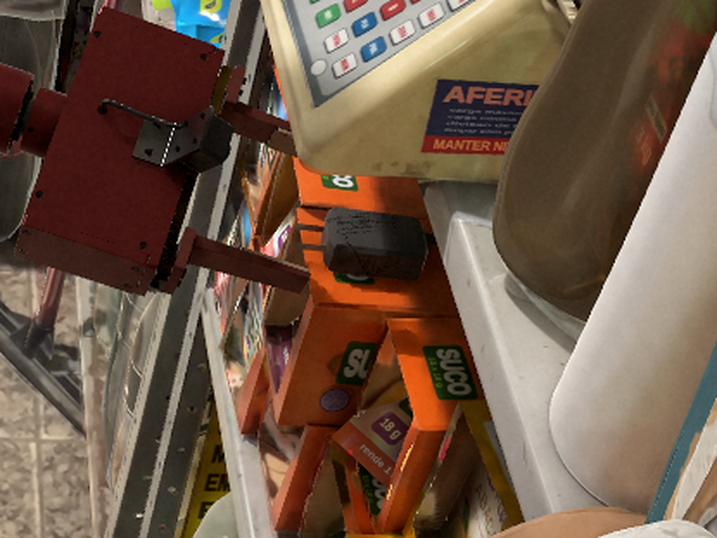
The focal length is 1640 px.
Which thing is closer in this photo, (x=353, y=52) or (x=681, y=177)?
(x=681, y=177)

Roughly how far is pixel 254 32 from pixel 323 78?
0.412 m

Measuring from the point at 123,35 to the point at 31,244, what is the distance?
0.129 m

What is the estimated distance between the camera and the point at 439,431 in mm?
929

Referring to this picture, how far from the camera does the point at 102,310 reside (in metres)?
1.768

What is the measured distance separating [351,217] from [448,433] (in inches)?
6.29

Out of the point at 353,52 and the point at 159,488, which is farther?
the point at 159,488

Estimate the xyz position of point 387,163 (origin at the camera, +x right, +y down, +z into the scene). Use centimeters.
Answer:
(1.4, -4.9, 76.1)

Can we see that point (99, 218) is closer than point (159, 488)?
Yes

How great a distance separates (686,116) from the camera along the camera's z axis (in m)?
0.567

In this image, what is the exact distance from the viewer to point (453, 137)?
759 mm

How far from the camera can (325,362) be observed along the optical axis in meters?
1.010

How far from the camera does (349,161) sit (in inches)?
29.77

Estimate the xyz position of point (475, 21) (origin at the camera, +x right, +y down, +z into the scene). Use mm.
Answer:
(52, -110, 732)

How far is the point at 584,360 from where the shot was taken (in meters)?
0.630

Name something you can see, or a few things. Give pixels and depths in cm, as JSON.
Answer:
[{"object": "dark grey plug charger", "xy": [356, 249], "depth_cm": 98.8}]

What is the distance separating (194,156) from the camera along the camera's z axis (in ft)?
2.870

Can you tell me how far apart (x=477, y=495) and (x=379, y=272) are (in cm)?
15.3
